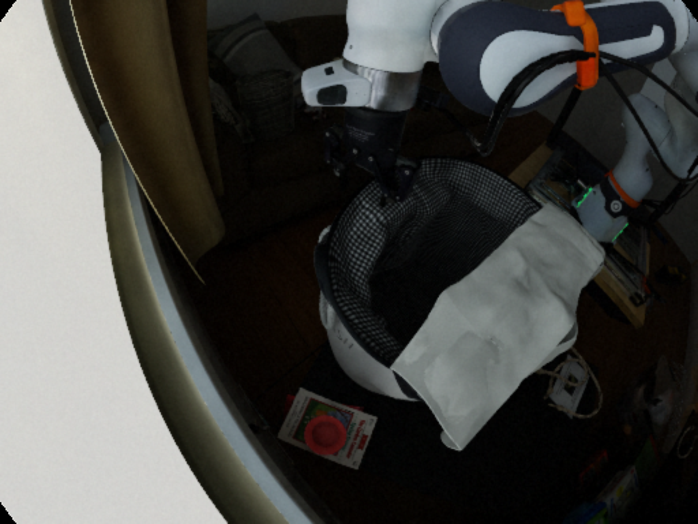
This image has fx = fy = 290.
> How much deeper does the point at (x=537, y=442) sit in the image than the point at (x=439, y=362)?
Roughly 31.8 cm.
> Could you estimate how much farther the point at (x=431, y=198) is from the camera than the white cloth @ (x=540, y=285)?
Roughly 15.1 cm.
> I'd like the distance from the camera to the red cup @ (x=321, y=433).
Roughly 55.5 cm.
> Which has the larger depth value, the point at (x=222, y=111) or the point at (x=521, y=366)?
The point at (x=222, y=111).
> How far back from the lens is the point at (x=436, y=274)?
Roughly 76.4 cm.
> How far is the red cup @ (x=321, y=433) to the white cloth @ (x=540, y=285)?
Roughly 51.5 cm.
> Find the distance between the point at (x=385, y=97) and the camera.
Roughly 26.1 cm.
